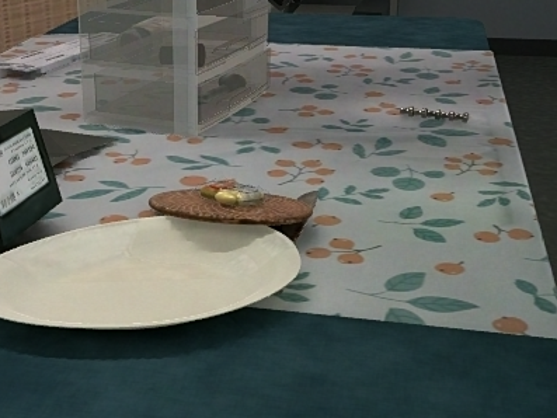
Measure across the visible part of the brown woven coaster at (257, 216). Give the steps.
Actual size ~ 14.1 cm
Edge pixels: (148, 203), (312, 213)
Size in the image = sqrt((312 - 148)**2 + (213 - 203)**2) = 164 px
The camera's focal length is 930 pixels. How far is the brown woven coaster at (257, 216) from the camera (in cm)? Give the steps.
Distance from the camera = focal length * actual size / size in the image = 930 * 14.1 / 164 = 80.0 cm
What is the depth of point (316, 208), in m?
0.857
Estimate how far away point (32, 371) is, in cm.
61.2
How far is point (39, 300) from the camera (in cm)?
69.8
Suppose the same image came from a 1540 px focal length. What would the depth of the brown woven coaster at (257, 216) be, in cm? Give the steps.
Distance from the camera = focal length * actual size / size in the image = 1540 * 14.1 / 164 = 132.4 cm
